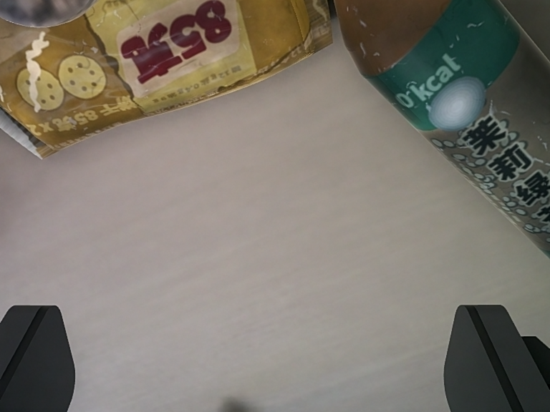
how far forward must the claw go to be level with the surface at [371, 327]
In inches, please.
around 8.6 in
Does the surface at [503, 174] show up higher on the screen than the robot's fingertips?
yes
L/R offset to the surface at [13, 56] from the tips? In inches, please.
left 4.7 in
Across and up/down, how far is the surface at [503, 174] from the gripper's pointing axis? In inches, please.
right 4.3 in / down 1.9 in
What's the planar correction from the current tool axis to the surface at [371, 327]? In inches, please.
right 2.8 in / down 7.9 in
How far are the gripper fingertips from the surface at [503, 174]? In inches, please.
around 7.9 in
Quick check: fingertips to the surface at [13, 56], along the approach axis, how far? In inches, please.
around 7.4 in
